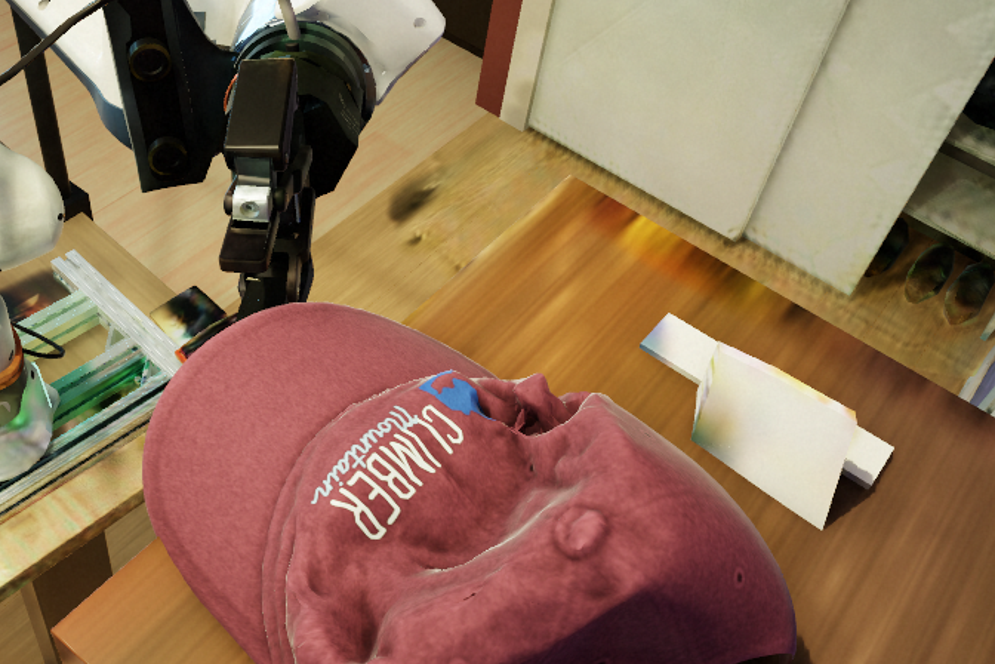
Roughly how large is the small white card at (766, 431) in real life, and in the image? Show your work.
Physical size ≈ 7.2 cm
Edges: (697, 392), (840, 472)
Size in the image = sqrt((840 - 697)^2 + (472 - 392)^2) = 164 px
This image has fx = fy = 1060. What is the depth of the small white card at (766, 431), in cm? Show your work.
Depth = focal length * physical size / size in the image = 1060 * 7.2 / 164 = 46.5 cm
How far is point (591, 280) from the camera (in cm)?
54.9
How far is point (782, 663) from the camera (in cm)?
40.9
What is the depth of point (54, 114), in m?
1.457
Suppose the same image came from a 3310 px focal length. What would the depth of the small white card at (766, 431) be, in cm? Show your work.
Depth = focal length * physical size / size in the image = 3310 * 7.2 / 164 = 145.3 cm
